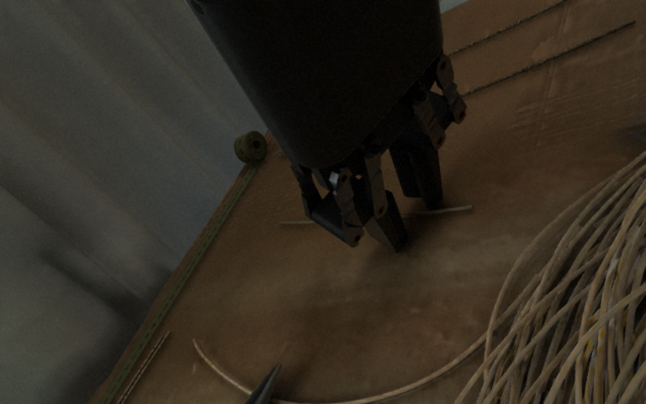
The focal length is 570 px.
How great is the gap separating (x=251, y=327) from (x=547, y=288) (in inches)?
8.29

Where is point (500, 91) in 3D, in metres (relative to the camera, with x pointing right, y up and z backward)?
(0.127, 0.079, -0.411)

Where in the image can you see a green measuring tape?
[256, 142]

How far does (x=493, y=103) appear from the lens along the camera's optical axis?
405 millimetres

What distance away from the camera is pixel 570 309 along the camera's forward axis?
0.23 m

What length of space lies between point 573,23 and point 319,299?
269mm

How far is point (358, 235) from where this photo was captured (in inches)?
11.50

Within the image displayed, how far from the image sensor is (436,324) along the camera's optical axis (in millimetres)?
290

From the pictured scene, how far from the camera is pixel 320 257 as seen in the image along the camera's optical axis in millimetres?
403

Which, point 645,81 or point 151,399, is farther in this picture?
point 151,399

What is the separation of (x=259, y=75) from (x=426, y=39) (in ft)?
0.28

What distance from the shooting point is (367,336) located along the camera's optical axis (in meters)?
0.32

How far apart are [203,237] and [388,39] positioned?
0.38m

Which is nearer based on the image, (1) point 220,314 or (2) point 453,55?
(1) point 220,314

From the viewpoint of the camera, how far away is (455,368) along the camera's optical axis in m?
0.26

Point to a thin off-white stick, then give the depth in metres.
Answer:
(446, 210), 0.346 metres

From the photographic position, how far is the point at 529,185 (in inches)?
12.62

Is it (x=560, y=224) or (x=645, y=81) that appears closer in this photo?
(x=560, y=224)

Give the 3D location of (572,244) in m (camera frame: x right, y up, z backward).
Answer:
(0.110, -0.019, -0.254)
